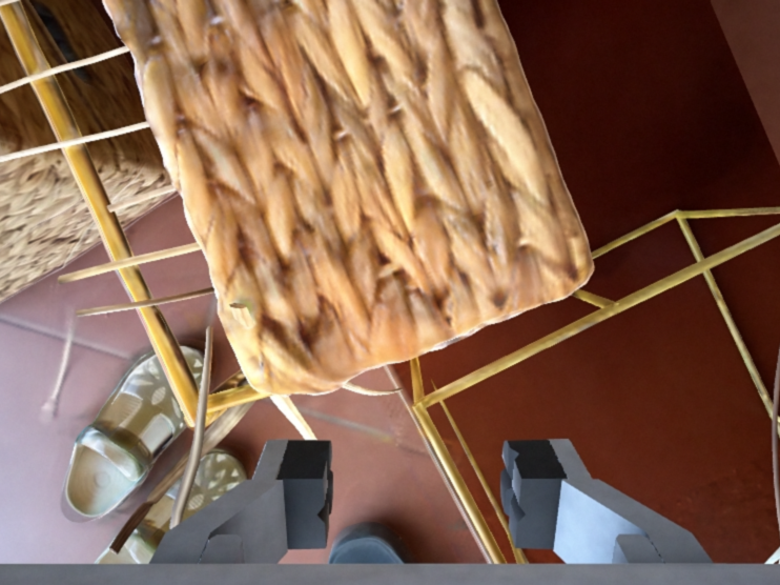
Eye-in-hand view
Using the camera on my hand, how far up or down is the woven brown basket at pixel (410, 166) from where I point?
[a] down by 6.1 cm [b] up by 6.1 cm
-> b
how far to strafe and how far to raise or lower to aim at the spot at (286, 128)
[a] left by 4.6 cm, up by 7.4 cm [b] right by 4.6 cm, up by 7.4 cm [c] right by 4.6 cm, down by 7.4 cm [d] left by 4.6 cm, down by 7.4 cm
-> a
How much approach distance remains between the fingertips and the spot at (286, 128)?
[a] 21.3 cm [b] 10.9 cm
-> b
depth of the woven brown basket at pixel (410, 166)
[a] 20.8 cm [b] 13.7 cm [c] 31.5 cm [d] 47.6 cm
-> a
